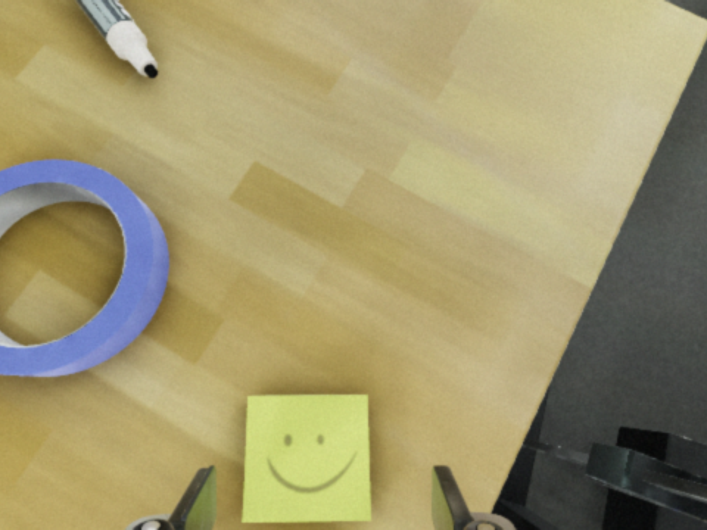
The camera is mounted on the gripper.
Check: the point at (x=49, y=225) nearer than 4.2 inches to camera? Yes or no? no
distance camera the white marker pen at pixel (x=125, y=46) 9.8 inches
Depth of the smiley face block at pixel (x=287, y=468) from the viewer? 7.9 inches
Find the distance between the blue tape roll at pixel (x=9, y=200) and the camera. 8.8 inches
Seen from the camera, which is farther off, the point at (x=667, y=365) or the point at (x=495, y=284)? the point at (x=667, y=365)
